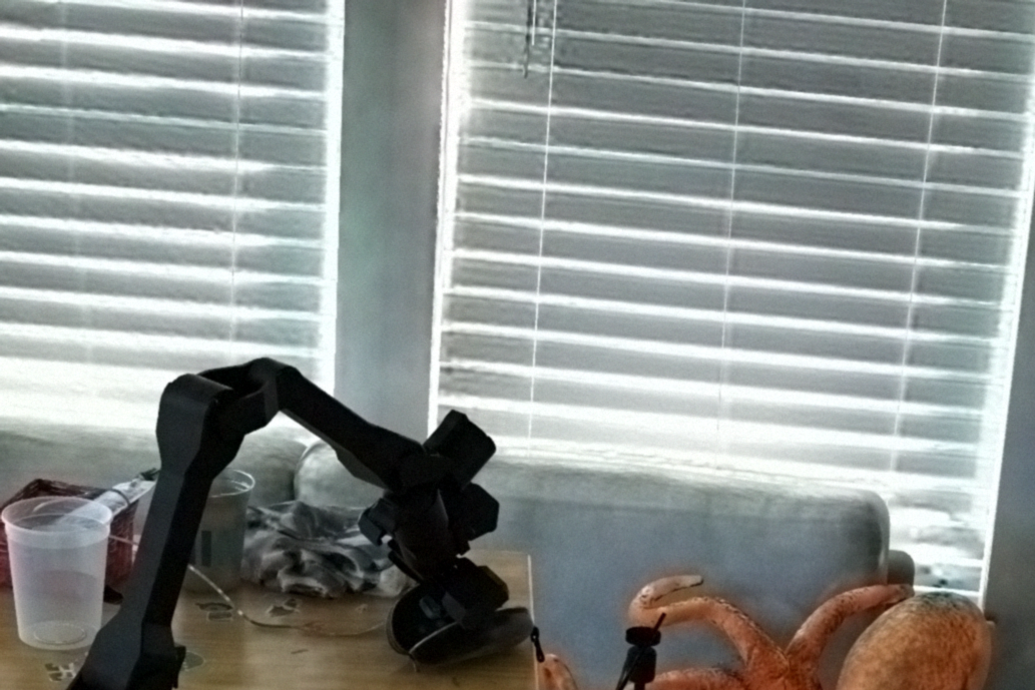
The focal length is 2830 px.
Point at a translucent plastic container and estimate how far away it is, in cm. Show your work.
Position in the image: (67, 611)
Endpoints: (57, 495), (57, 649)
Span in the image = 649 - 495 = 154 px
Actual span ≈ 17.0 cm
Distance from the camera = focal length · actual span / span in the image = 2830 · 17.0 / 154 = 312.4 cm
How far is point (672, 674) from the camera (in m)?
3.877
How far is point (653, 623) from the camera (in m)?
3.979
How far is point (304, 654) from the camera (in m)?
3.034
